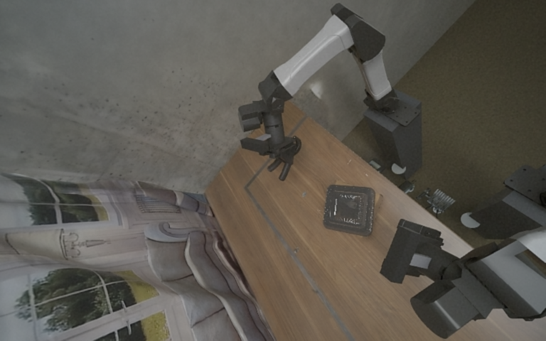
width (the clamshell container located at [356, 213])	15.0 cm
